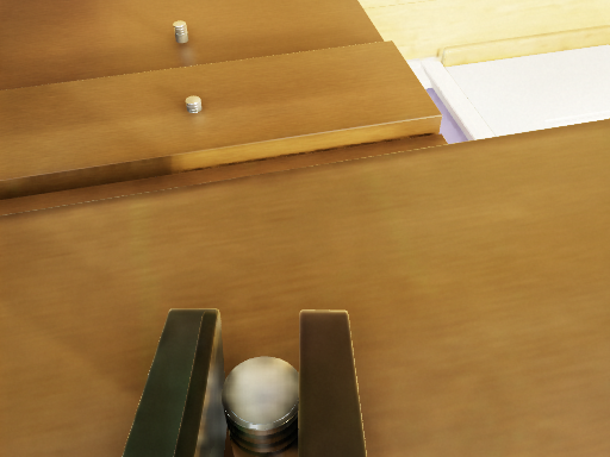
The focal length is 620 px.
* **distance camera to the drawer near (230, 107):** 45.9 cm.
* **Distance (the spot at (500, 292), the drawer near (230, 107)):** 36.9 cm.
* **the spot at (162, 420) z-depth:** 6.5 cm.
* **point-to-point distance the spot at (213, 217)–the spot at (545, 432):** 7.5 cm.
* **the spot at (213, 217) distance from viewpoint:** 13.1 cm.
